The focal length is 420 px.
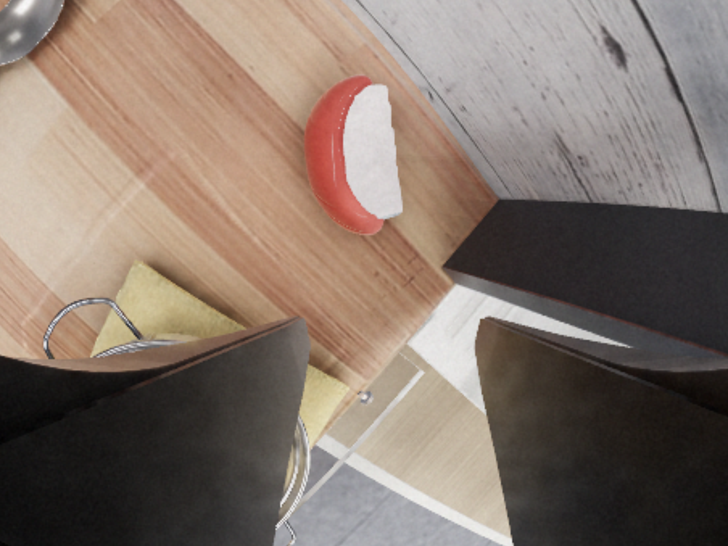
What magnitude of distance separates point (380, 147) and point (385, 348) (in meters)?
0.093

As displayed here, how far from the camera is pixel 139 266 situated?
0.142 m

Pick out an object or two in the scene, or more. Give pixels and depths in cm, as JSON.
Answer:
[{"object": "white cabinet door", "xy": [406, 493], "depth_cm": 36.0}, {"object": "spoon", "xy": [37, 20], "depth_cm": 11.4}]

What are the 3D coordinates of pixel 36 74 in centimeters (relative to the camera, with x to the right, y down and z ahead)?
(-13.5, -8.0, 12.1)

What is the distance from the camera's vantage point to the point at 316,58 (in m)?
0.160

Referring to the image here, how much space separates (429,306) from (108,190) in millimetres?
151

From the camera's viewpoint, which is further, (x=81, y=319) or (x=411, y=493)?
(x=411, y=493)

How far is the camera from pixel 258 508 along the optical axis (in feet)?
0.213

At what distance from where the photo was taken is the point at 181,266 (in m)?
0.157

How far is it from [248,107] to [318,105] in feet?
0.101

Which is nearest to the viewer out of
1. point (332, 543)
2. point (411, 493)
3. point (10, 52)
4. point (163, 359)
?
point (163, 359)

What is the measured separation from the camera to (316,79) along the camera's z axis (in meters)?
0.161

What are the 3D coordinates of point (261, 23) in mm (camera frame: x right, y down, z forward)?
(-44, -103, 149)

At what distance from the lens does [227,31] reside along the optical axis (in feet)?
0.477

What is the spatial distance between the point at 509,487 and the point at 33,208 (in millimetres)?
186

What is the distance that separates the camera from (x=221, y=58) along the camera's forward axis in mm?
147

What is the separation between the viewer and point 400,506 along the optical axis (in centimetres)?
96.7

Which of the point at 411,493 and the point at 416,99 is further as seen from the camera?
the point at 411,493
